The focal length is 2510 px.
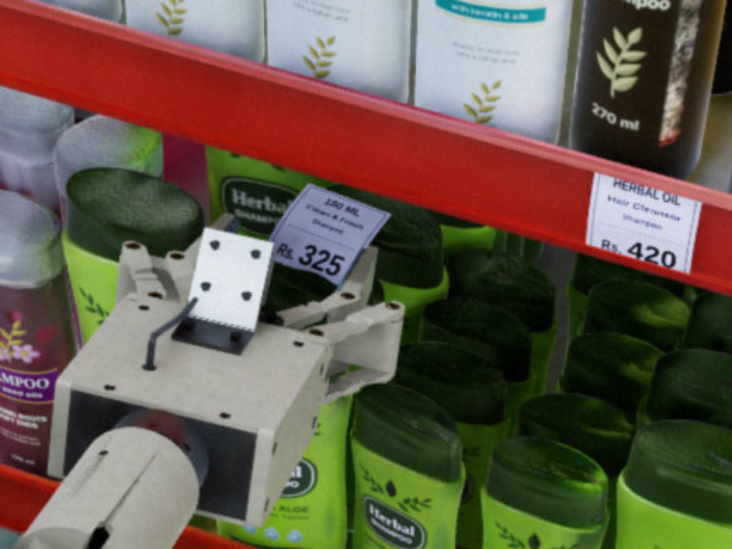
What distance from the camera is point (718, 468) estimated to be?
3.343ft

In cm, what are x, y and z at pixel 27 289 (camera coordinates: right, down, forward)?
(-15.0, 0.7, 111.0)

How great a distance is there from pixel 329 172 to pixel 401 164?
0.100 feet

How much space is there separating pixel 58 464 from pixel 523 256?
45.6cm

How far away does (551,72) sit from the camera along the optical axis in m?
0.90

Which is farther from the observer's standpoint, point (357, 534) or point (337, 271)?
point (357, 534)

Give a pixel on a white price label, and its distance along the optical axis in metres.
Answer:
(326, 221), 1.099 metres

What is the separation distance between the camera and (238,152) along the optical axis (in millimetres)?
965

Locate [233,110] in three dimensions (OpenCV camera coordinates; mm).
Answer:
(-50, -62, 953)

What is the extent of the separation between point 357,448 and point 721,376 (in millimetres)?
165

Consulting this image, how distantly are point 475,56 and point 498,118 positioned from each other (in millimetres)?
31

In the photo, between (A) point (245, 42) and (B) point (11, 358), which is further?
(B) point (11, 358)

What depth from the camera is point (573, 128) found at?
925 mm

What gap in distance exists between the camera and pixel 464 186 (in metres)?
0.94

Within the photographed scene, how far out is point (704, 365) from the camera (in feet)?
3.46

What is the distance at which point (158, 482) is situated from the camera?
2.753 feet

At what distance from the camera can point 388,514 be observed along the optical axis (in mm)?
1121

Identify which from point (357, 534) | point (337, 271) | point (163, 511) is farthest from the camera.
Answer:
point (357, 534)
